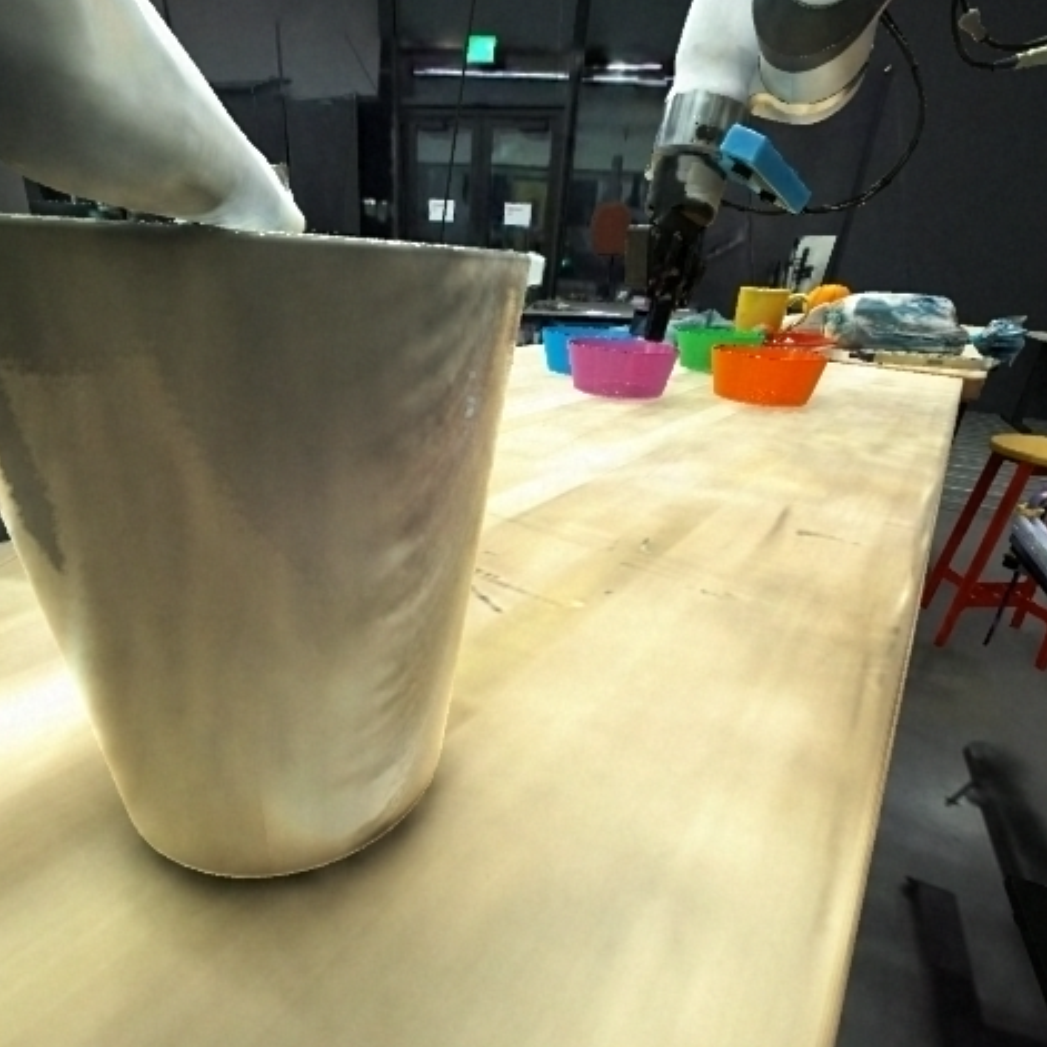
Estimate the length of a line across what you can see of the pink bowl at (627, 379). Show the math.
Actual size ~ 10.3 cm
Edge pixels: (571, 369), (672, 369)
Size in the image = 672 - 571 = 101 px
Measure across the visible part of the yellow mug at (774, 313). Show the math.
Actual size ~ 12.2 cm
Edge pixels: (738, 305), (804, 321)
Size in the image = sqrt((804 - 738)**2 + (321 - 305)**2) = 68 px
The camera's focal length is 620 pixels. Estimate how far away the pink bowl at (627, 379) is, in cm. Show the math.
Distance = focal length * actual size / size in the image = 620 * 10.3 / 101 = 63.2 cm
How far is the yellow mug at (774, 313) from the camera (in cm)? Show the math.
Distance = focal length * actual size / size in the image = 620 * 12.2 / 68 = 111.2 cm
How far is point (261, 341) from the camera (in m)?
0.074
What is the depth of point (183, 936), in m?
0.118
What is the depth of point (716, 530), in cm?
32.5
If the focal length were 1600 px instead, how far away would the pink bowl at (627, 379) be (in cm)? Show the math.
Distance = focal length * actual size / size in the image = 1600 * 10.3 / 101 = 163.2 cm
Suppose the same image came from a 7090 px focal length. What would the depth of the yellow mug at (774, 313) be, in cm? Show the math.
Distance = focal length * actual size / size in the image = 7090 * 12.2 / 68 = 1272.0 cm
